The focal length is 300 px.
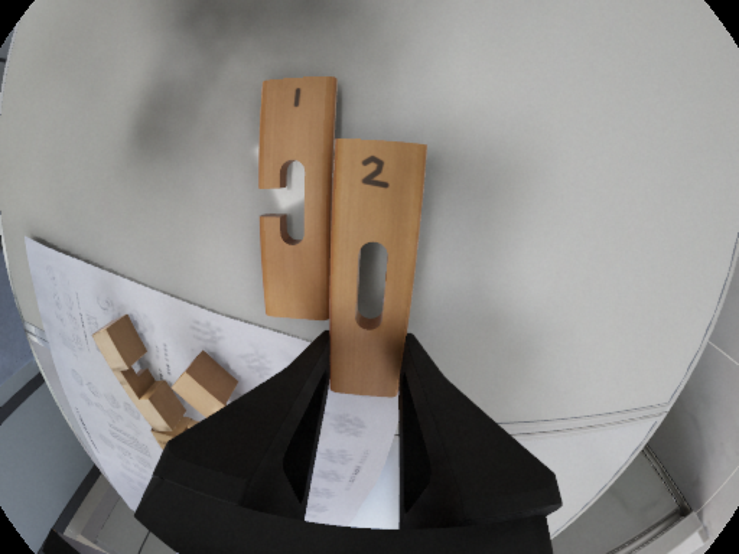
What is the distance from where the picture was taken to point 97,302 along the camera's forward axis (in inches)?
4.99

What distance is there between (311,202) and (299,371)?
2.27 inches

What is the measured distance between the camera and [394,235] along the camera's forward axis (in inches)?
3.54

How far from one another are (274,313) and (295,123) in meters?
0.074

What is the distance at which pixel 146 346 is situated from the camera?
0.448 feet

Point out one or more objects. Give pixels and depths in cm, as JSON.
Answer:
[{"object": "slotted wooden bar", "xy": [364, 345], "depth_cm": 10.4}, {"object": "slotted wood stick", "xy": [298, 113], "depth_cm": 9.1}, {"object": "notched square bar", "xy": [147, 390], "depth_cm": 13.4}, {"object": "notched wood stick", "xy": [202, 391], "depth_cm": 11.8}]

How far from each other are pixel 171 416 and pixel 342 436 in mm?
103

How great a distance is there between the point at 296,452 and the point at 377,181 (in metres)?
0.090

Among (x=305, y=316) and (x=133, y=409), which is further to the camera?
(x=133, y=409)

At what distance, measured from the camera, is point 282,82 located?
8.7cm

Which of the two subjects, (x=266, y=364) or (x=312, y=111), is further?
(x=266, y=364)

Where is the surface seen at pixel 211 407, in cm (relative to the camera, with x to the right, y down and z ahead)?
(-7.7, 6.3, 12.2)

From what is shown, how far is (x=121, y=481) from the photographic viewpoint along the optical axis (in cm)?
21.1

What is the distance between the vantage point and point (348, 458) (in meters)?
0.158

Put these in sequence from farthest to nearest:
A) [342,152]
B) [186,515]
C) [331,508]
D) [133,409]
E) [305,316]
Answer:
1. [331,508]
2. [133,409]
3. [305,316]
4. [342,152]
5. [186,515]

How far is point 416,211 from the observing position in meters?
0.087

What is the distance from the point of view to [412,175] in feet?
0.273

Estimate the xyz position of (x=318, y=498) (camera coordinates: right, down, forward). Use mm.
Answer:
(-38, 166, 180)
